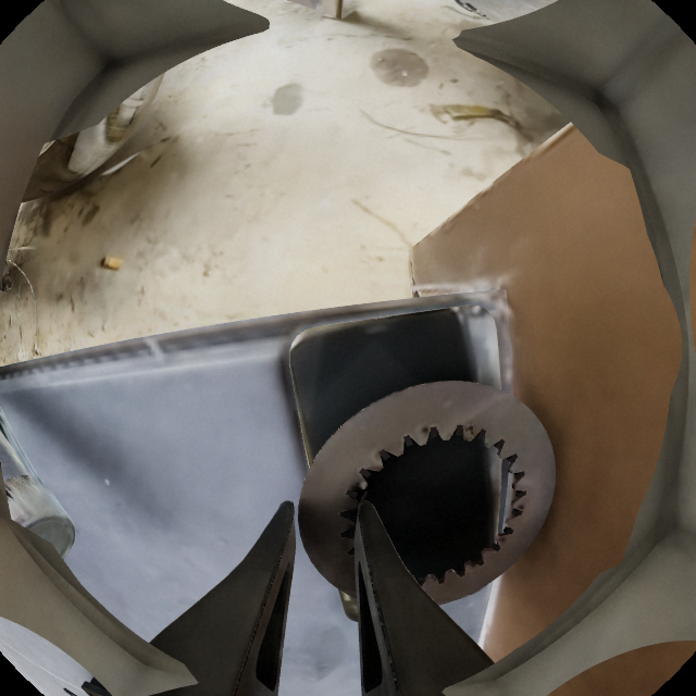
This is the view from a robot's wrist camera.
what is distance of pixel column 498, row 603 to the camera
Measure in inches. 4.9 in.
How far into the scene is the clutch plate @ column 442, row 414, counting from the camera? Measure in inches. The camera is 3.7 in from the clutch plate @ column 442, row 414.
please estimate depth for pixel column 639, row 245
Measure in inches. The camera is 2.1 in from pixel column 639, row 245.
